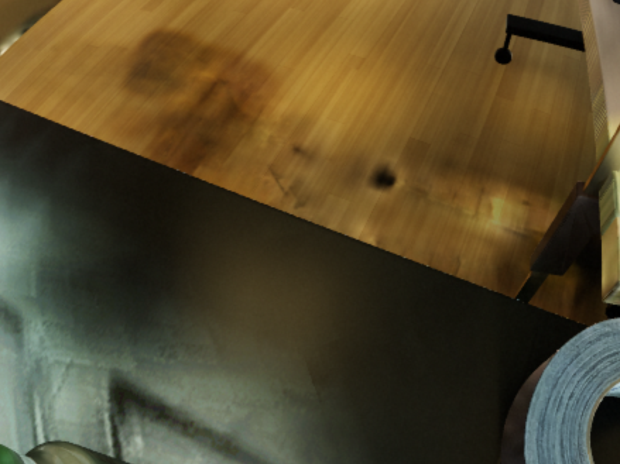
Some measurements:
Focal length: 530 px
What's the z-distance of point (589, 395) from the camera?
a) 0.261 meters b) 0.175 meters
a)
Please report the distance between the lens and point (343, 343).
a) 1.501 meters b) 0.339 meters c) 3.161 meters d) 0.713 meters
b)
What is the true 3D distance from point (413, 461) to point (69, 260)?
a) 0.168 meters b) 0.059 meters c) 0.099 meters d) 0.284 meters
d)
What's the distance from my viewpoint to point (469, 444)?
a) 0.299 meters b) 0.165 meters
a)
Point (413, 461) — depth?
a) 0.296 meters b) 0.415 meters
a)
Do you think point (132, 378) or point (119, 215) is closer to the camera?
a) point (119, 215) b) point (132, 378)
b)
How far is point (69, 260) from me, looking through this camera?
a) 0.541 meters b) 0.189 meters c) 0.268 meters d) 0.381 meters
d)
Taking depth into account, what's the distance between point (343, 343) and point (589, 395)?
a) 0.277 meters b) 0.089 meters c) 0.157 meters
c)
